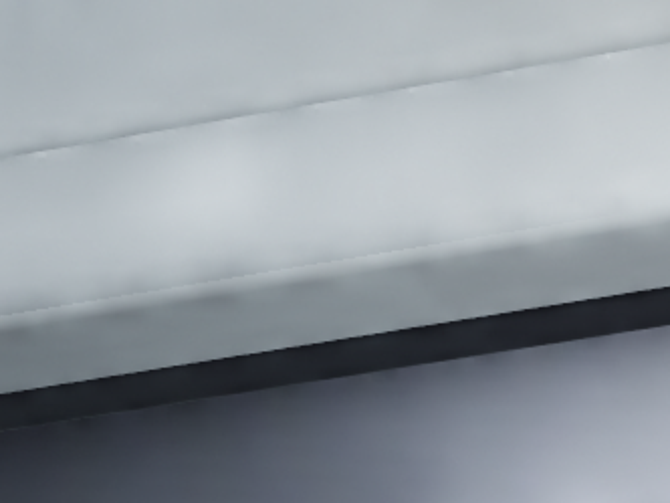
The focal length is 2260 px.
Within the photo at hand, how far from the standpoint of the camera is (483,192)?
187 millimetres

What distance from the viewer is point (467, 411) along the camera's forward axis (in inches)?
8.93

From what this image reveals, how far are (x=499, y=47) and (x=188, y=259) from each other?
0.03 m

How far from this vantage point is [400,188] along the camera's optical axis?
188 millimetres

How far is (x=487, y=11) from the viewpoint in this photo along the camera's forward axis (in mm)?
190

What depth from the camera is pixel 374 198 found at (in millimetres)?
188

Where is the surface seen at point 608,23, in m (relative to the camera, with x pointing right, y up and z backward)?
(0.023, 0.019, -0.188)

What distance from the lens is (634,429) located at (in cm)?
22.4

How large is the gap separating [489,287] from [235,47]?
0.100 ft

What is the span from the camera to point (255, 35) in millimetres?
193

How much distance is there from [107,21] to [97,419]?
0.05 meters

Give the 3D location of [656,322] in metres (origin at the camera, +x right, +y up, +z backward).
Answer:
(0.031, -0.007, -0.221)

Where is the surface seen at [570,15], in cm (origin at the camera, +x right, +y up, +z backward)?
(2.0, 2.0, -18.9)

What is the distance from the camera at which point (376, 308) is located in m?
0.20

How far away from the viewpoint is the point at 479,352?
0.734ft
